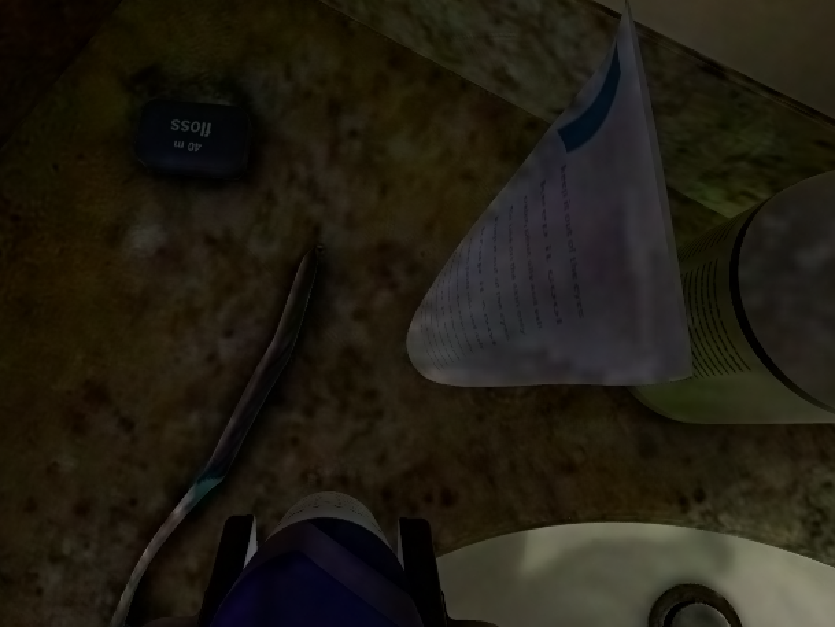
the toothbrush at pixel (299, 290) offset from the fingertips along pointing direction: 5 inches
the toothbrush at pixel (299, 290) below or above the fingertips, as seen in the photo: above
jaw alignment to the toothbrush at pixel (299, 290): 1 inch to the left, then 1 inch up
